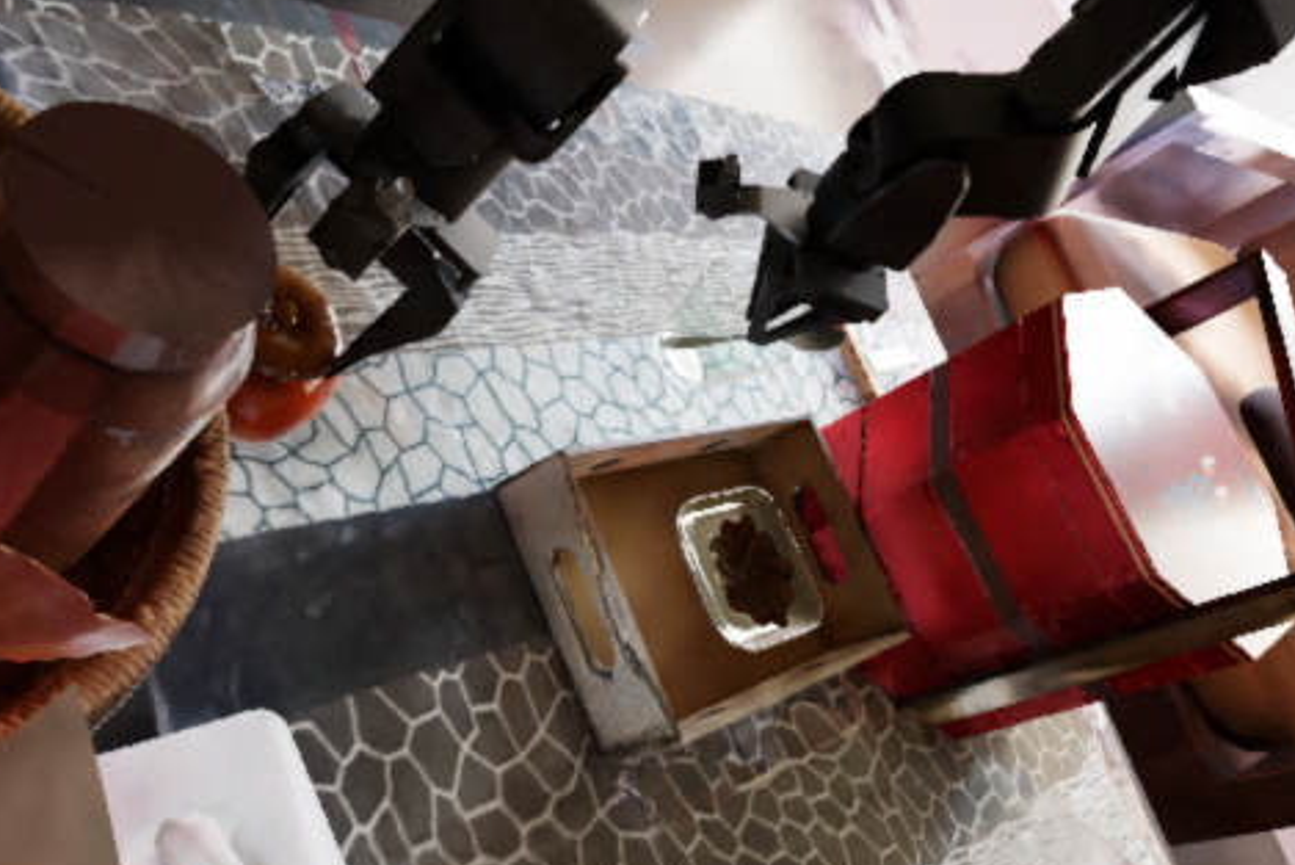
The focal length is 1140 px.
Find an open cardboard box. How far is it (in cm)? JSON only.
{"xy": [578, 576], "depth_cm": 69.3}
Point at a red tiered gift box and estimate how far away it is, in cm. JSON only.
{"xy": [1069, 468], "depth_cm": 69.9}
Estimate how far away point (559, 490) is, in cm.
64.1
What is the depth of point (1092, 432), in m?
0.697
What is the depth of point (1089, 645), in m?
0.733
